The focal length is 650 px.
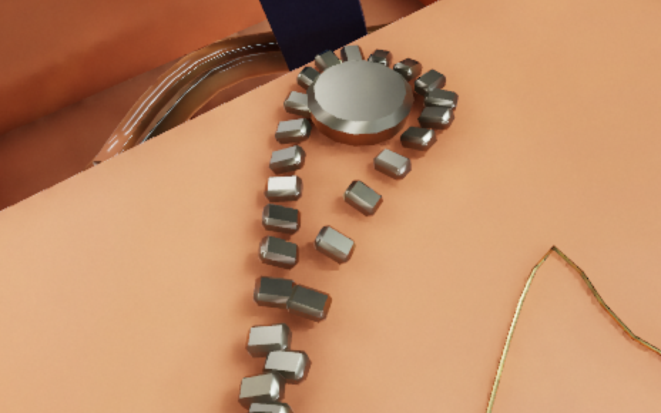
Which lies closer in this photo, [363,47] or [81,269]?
[81,269]

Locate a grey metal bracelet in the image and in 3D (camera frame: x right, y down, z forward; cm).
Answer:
[344, 113], at (0.3, -2.1, 14.9)

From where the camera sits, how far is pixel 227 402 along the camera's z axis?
0.396 ft

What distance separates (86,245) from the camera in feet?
0.454

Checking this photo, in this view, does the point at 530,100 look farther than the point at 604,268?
Yes

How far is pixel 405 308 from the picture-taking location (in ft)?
0.432

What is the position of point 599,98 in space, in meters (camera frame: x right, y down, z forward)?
(0.069, -0.028, 0.165)

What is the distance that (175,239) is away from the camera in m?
0.139

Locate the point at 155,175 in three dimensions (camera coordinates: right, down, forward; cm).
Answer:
(-3.9, -0.7, 14.9)

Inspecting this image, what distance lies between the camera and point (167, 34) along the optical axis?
0.836 ft

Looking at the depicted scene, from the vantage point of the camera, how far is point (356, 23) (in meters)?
0.192

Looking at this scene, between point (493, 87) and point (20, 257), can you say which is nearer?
point (20, 257)

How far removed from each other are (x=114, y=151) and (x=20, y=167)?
3.12 inches

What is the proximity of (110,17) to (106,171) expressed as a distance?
0.107 meters

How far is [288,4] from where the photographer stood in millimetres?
182

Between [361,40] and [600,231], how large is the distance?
7.9 centimetres

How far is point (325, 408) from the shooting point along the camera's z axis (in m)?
0.120
